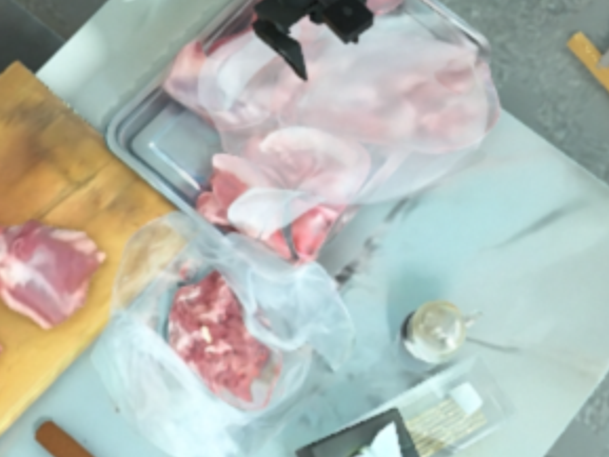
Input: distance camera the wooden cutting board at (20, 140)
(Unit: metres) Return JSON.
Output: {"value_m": 1.84}
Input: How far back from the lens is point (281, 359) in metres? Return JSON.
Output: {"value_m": 1.75}
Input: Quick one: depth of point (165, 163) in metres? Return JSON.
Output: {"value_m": 1.87}
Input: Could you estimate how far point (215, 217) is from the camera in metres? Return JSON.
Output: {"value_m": 1.80}
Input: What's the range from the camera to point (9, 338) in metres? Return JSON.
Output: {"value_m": 1.76}
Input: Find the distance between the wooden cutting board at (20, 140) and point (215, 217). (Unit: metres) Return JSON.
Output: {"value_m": 0.27}
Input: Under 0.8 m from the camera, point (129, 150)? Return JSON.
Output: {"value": false}
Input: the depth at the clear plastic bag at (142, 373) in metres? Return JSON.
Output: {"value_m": 1.72}
